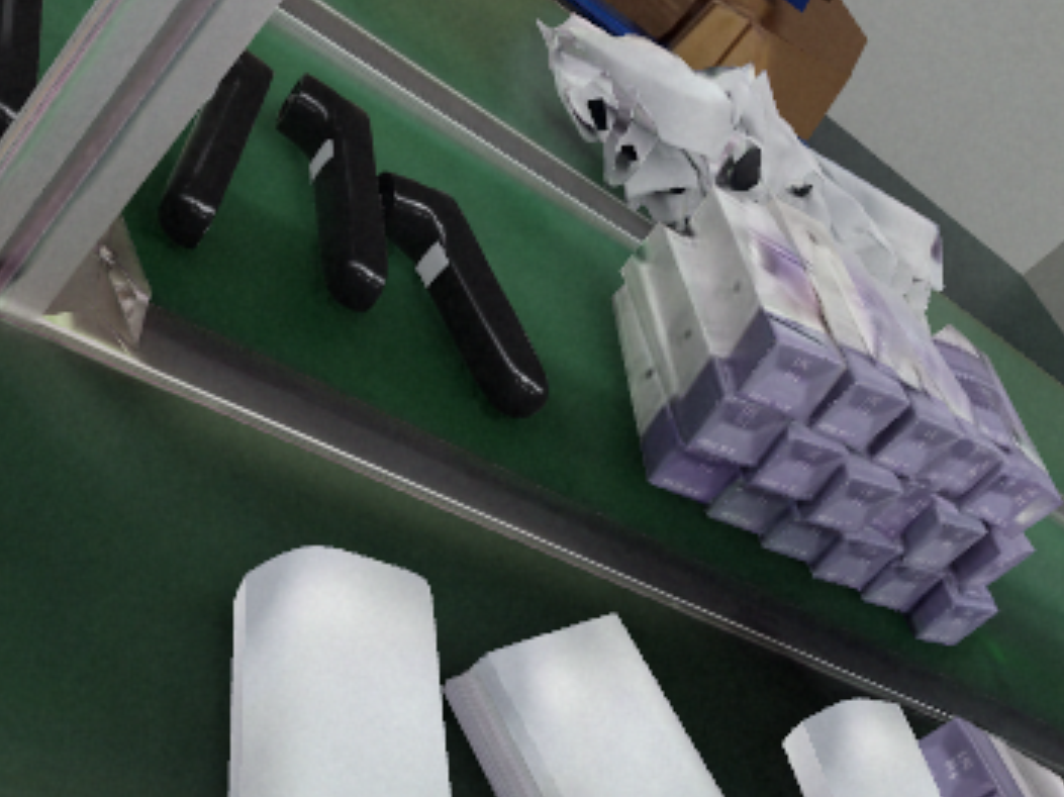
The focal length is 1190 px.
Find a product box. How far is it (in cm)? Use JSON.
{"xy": [756, 319], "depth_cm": 65.6}
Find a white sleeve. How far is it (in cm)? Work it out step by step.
Position in the image: (344, 625)
Opposite edges: (230, 707), (441, 707)
Span in pixels = 441 - 230 = 211 px
True span ≈ 6.6 cm
Distance = focal length × true span / span in pixels = 1190 × 6.6 / 211 = 37.2 cm
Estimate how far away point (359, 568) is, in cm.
40.8
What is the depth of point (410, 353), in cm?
61.7
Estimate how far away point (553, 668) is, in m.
0.476
